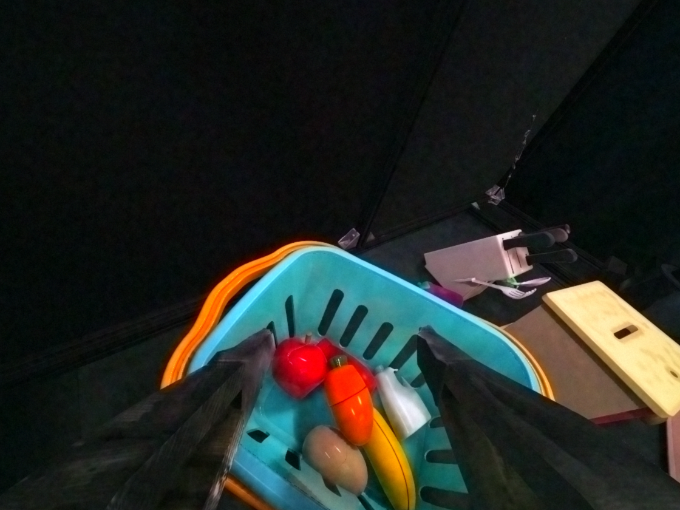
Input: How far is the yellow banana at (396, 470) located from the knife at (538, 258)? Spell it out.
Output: three hundred thirty millimetres
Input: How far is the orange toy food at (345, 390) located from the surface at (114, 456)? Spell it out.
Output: one hundred eighty-nine millimetres
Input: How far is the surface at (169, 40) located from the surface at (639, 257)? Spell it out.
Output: one thousand twenty millimetres
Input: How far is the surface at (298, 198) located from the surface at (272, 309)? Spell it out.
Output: one hundred thirty-eight millimetres
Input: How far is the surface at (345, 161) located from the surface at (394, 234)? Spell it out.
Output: two hundred twenty-five millimetres
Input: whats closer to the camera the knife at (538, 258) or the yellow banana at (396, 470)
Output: the yellow banana
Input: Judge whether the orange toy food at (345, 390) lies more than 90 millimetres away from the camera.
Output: yes
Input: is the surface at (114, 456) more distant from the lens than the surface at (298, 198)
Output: no
